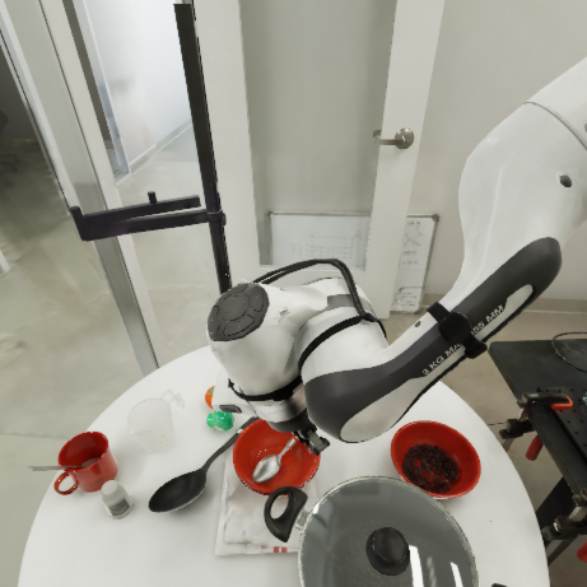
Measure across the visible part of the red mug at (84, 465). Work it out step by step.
Real size ≈ 10.8 cm
Opposite edges: (81, 434), (87, 492)
Size in the image = √((87 - 81)² + (492 - 434)²) = 58 px
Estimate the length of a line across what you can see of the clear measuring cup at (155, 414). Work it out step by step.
Real size ≈ 10.9 cm
Opposite edges: (144, 449), (161, 396)
Size in the image = √((161 - 144)² + (449 - 396)²) = 56 px
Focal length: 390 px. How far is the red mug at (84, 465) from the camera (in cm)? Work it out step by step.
Depth = focal length · real size / size in the image = 390 · 10.8 / 58 = 72.6 cm
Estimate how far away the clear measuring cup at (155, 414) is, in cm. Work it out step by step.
Depth = focal length · real size / size in the image = 390 · 10.9 / 56 = 75.9 cm
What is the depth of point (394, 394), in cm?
34.1
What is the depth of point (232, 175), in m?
1.851
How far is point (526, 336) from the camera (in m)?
2.202
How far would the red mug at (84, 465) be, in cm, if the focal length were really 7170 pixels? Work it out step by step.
Depth = focal length · real size / size in the image = 7170 · 10.8 / 58 = 1335.1 cm
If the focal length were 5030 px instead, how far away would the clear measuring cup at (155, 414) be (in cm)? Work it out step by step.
Depth = focal length · real size / size in the image = 5030 · 10.9 / 56 = 979.1 cm
